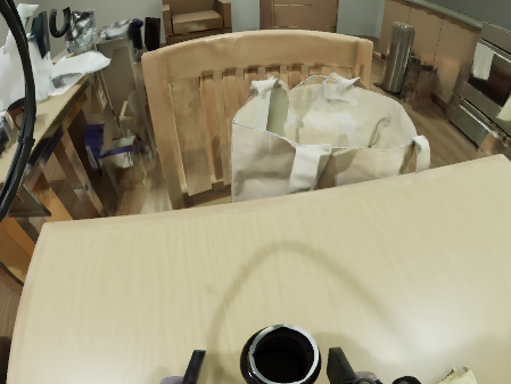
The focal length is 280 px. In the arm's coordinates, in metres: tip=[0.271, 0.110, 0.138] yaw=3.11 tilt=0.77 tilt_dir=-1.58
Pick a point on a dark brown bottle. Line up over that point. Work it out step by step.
Dark brown bottle: pixel (287, 367)
Going straight down, the gripper lands at: (264, 365)
Error right in the picture: about 0.017 m
Error up in the picture: about -0.002 m
Picture right, in the arm's axes = (cos(yaw), sin(yaw)) = (cos(3.11), sin(3.11)) = (-1.000, 0.032)
Picture up, in the arm's axes = (-sin(yaw), cos(yaw)) = (-0.032, -1.000)
Move = error right * picture right + error up * picture up = 0.017 * (-1.000, 0.032) + (-0.002) * (-0.032, -1.000) = (-0.017, 0.003) m
Target = tip + move = (0.271, 0.110) + (-0.017, 0.003) = (0.254, 0.113) m
Length of the move = sqrt((-0.017)^2 + 0.003^2) = 0.017 m
Already lined up (within 0.02 m)? 0.017 < 0.02, so yes
